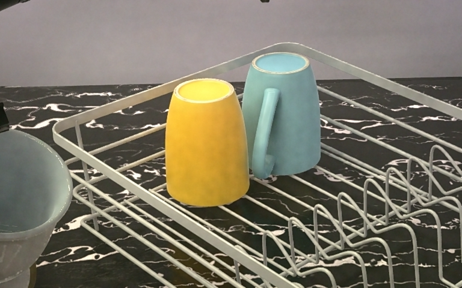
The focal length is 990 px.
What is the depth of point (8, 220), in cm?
65.2
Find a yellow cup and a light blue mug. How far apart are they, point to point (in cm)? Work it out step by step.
Yellow cup: pixel (192, 156), depth ≈ 91.2 cm
Light blue mug: pixel (273, 148), depth ≈ 97.0 cm
Difference in the image plane ≈ 7.8 cm
Depth difference = 97.0 − 91.2 = 5.8 cm
Straight-line distance = √(difference in the image plane² + depth difference²) = √(7.8² + 5.8²) = 9.7 cm
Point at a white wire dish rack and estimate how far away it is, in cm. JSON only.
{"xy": [247, 262], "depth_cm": 70.0}
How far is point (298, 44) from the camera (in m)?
1.04
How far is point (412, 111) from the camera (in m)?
1.17
